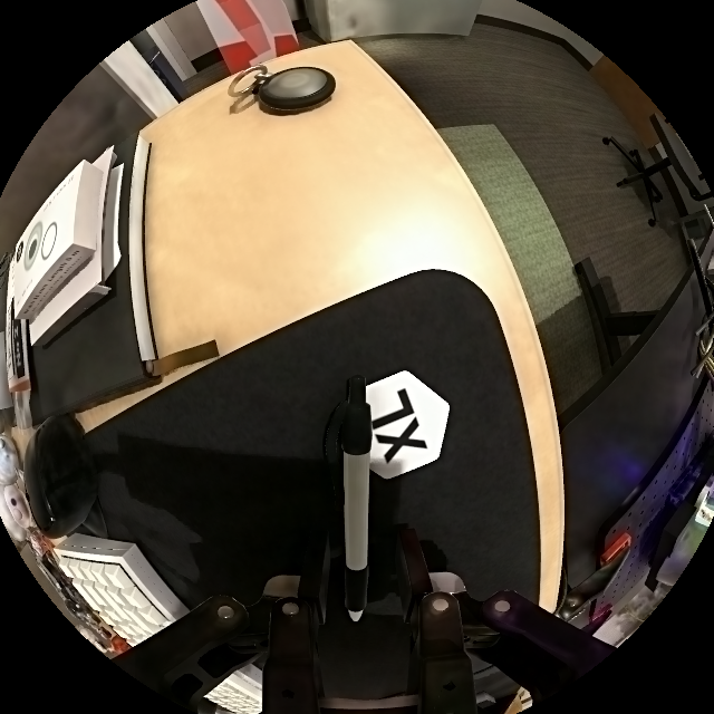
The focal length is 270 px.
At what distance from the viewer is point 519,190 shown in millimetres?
815

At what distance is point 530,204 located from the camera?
819 millimetres

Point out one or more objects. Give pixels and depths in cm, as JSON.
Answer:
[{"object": "black notebook", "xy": [89, 364], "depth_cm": 8.8}, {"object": "black mouse", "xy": [64, 435], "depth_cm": 8.8}, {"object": "white keyboard", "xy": [129, 553], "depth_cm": 9.3}, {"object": "white box", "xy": [79, 229], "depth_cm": 5.9}, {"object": "round black disc", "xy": [282, 95], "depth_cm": 8.5}, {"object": "pen", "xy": [356, 527], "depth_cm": 9.2}]

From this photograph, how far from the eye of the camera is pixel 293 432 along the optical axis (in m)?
0.101

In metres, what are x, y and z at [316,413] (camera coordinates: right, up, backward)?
(-0.016, -0.021, -0.100)

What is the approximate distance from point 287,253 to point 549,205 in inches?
49.94

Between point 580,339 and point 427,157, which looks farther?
point 580,339

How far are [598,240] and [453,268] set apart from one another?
1419 mm

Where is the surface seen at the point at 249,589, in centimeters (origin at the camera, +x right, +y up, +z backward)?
(-6.3, -13.7, -10.7)

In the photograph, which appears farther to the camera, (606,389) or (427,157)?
(606,389)

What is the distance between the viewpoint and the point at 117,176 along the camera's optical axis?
7.9 cm

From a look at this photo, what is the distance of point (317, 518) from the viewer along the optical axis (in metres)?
0.103

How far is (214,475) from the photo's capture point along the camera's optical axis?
0.335ft

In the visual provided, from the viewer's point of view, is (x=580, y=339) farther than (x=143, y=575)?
Yes

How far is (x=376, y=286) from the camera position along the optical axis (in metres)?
0.101

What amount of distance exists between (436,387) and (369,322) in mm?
36

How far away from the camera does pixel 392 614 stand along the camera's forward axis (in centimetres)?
10.9

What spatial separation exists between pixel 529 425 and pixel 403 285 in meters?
0.086
